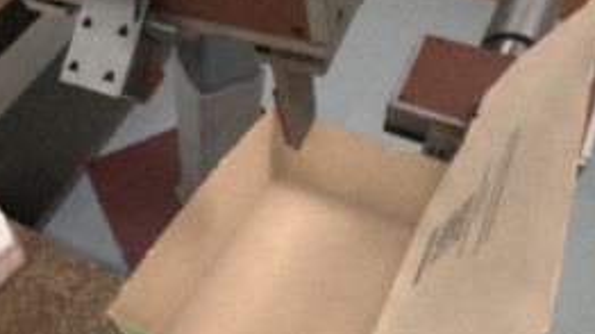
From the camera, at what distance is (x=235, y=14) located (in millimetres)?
161

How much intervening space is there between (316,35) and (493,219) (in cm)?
8.4

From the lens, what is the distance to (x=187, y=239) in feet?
0.93

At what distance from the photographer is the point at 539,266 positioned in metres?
0.12

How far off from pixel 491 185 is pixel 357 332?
126mm

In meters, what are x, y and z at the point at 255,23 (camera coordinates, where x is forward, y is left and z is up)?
(0.161, 0.014, 0.044)

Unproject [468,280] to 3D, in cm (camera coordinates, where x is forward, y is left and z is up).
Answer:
(16.6, -5.2, -3.5)

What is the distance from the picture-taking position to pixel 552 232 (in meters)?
0.13

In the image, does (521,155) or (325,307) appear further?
(325,307)

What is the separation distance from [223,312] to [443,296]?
0.486 feet

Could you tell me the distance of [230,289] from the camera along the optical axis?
11.82 inches

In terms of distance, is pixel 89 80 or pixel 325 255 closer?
pixel 89 80

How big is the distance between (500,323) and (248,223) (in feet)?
0.73

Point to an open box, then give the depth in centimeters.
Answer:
(307, 253), 32.2 centimeters

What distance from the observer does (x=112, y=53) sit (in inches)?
6.66

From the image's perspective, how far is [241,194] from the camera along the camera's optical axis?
0.33 meters

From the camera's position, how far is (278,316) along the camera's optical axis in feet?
0.95

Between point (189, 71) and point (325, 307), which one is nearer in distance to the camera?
point (325, 307)
